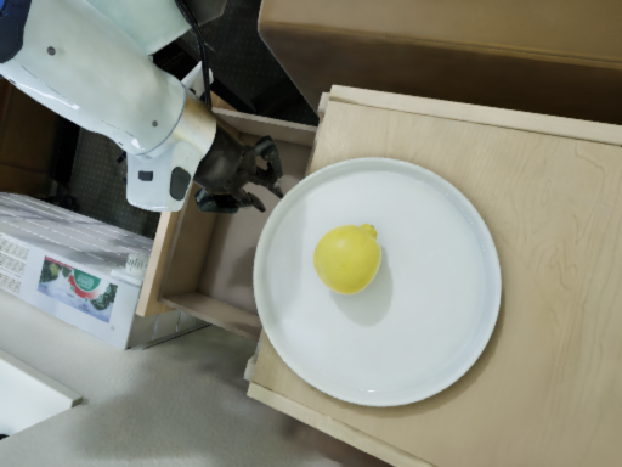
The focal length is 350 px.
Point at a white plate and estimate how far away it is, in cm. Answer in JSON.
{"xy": [380, 364], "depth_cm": 37.8}
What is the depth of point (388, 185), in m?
0.385
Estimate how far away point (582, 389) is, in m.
0.327
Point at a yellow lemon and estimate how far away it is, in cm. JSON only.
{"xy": [356, 260], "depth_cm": 33.3}
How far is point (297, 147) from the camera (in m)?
0.620
